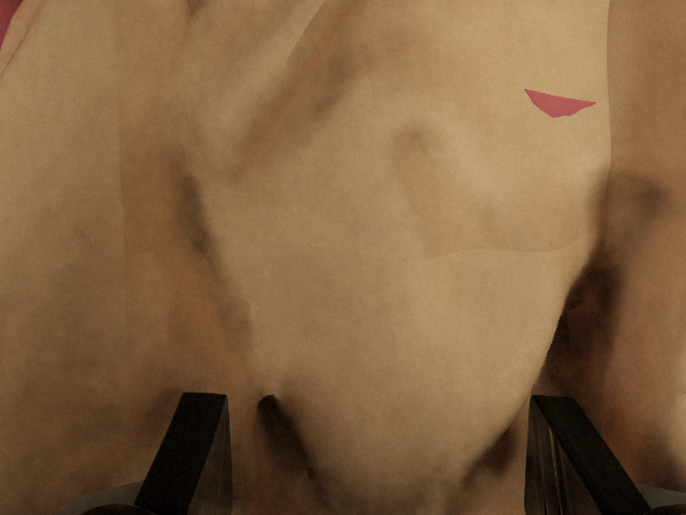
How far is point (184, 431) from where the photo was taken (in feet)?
0.411

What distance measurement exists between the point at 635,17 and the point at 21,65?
100 mm

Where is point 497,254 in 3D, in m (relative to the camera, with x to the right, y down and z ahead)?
(0.025, 0.000, 0.142)

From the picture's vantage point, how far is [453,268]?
14.0 cm

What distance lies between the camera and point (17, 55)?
138mm

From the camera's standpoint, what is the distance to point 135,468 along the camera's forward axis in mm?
149

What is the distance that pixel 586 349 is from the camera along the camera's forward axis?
0.538 ft

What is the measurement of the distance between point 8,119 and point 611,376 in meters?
0.109

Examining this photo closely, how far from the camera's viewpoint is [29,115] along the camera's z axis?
0.443ft

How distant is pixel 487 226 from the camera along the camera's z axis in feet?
0.477

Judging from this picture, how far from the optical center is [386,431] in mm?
140

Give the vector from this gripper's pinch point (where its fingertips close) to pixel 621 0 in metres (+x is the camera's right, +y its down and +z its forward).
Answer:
(0.041, -0.074, 0.004)

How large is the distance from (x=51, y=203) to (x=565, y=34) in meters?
0.091

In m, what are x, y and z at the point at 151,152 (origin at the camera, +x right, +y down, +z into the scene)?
(-0.031, -0.017, 0.142)

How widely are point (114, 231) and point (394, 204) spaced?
0.044 meters

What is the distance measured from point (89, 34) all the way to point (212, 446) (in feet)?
0.215

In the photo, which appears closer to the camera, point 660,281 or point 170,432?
point 170,432

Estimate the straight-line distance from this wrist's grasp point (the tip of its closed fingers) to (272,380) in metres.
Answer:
0.024

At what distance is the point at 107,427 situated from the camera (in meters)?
0.142

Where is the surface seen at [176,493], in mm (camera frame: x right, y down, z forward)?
(-20, 29, 109)

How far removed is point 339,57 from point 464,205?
31 mm

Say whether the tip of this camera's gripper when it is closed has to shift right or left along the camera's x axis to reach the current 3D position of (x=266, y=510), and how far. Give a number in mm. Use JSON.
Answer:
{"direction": "left", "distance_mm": 19}

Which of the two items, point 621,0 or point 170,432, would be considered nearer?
point 170,432
